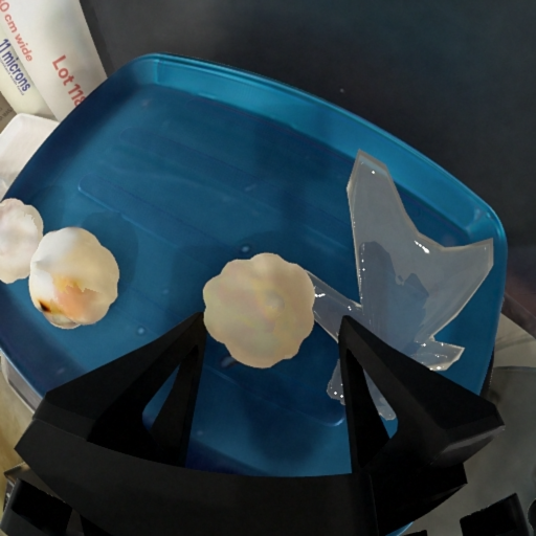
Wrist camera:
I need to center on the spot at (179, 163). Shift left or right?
left
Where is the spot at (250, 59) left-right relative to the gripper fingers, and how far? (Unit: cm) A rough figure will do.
left: 2 cm
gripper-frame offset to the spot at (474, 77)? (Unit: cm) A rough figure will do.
right: 14 cm, up: 14 cm, forward: 8 cm
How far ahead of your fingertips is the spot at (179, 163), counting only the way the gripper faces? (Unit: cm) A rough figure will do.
approx. 6 cm
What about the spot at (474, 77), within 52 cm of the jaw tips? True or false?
true
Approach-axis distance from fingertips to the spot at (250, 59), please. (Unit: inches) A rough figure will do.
approx. 6 in
